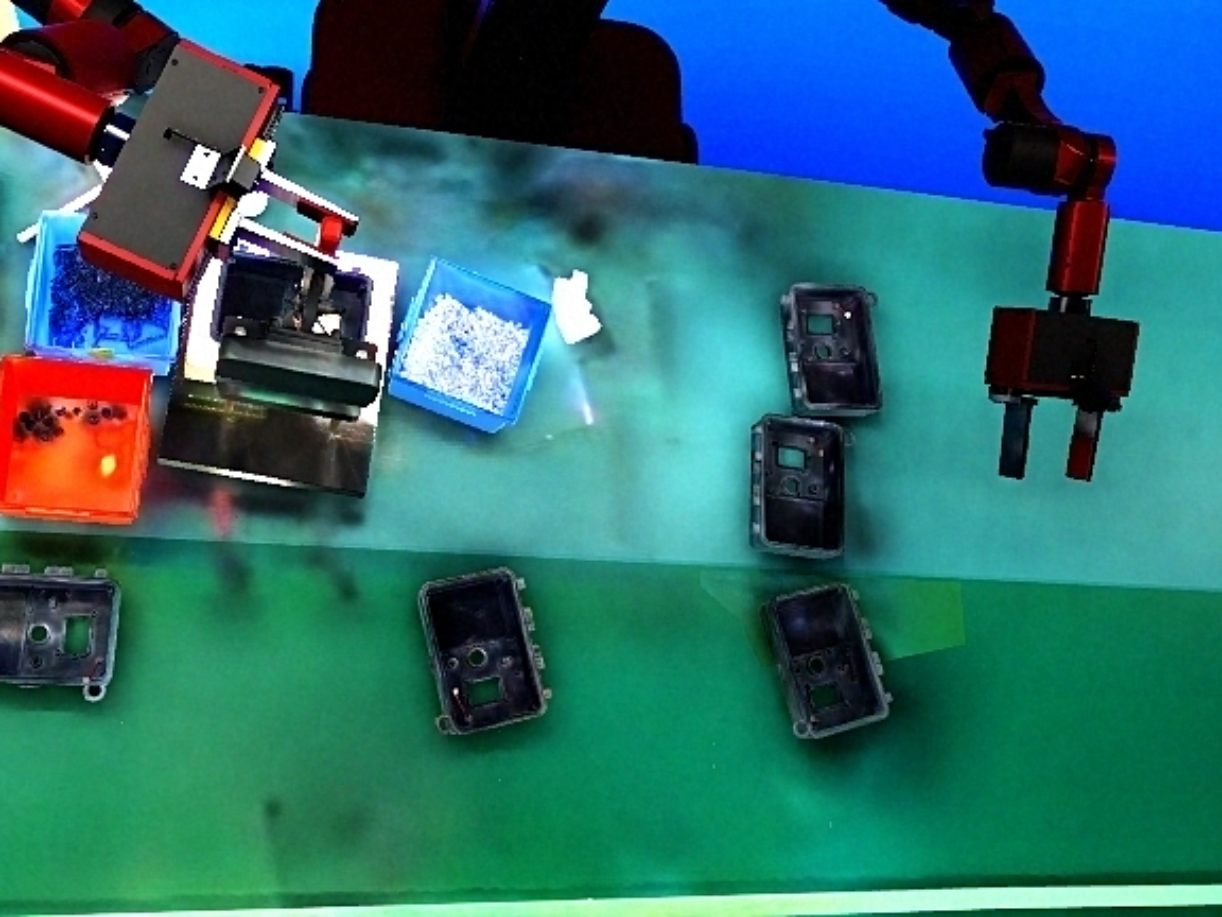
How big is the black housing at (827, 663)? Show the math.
Actual size: about 13.9 cm
Endpoints: (806, 588), (846, 729)
Apparent size = sqrt((846 - 806)^2 + (729 - 588)^2) = 147 px
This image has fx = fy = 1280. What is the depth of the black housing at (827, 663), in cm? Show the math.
Depth = focal length * actual size / apparent size = 1280 * 13.9 / 147 = 121.0 cm
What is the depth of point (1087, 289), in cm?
120.4
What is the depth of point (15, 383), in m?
1.140
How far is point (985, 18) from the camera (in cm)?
138.6
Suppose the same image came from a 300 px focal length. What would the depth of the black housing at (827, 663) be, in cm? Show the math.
Depth = focal length * actual size / apparent size = 300 * 13.9 / 147 = 28.4 cm
